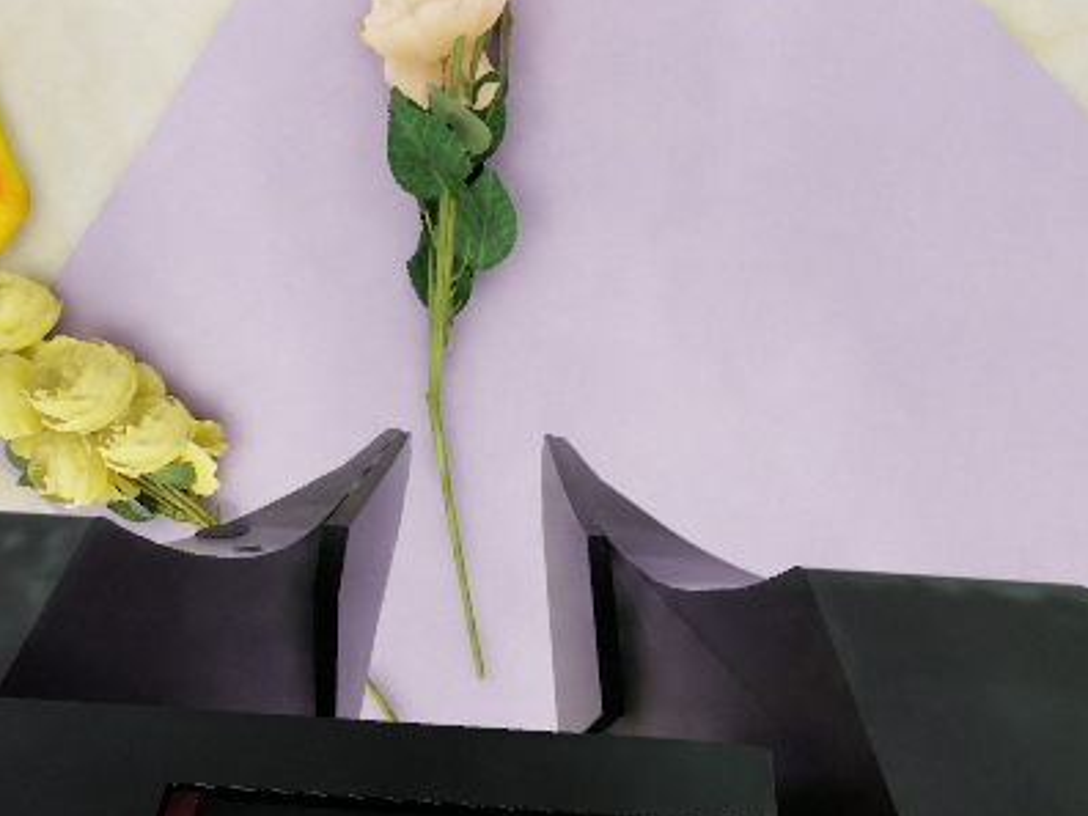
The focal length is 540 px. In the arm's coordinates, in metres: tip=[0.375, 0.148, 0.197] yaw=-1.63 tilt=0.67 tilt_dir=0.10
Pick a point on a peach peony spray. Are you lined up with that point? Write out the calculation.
Peach peony spray: pixel (410, 31)
Going straight down, the gripper lands at: (527, 336)
Offset right in the image ≈ -0.052 m
Offset up in the image ≈ 0.130 m
Image right, in the arm's axes = (cos(yaw), sin(yaw)) = (cos(-1.63), sin(-1.63)) = (-0.059, -0.998)
Image up, in the arm's axes = (-sin(yaw), cos(yaw)) = (0.998, -0.059)
Move = offset right · image right + offset up · image up = -0.052 · (-0.059, -0.998) + 0.130 · (0.998, -0.059) = (0.133, 0.044) m
Goal = tip + move = (0.375, 0.148) + (0.133, 0.044) = (0.508, 0.192) m
Distance to move = √(0.133² + 0.044²) = 0.140 m
Lined up (within 0.02 m)? 0.140 ≥ 0.02, so no
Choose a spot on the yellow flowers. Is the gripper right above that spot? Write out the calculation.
Yellow flowers: pixel (59, 410)
Going straight down, the gripper lands at: (527, 336)
Offset right in the image ≈ -0.247 m
Offset up in the image ≈ -0.048 m
Image right, in the arm's axes = (cos(yaw), sin(yaw)) = (cos(-1.63), sin(-1.63)) = (-0.059, -0.998)
Image up, in the arm's axes = (-sin(yaw), cos(yaw)) = (0.998, -0.059)
Move = offset right · image right + offset up · image up = -0.247 · (-0.059, -0.998) + (-0.048) · (0.998, -0.059) = (-0.033, 0.249) m
Goal = tip + move = (0.375, 0.148) + (-0.033, 0.249) = (0.342, 0.397) m
Distance to move = √((-0.033)² + 0.249²) = 0.251 m
Lined up (within 0.02 m)? 0.251 ≥ 0.02, so no
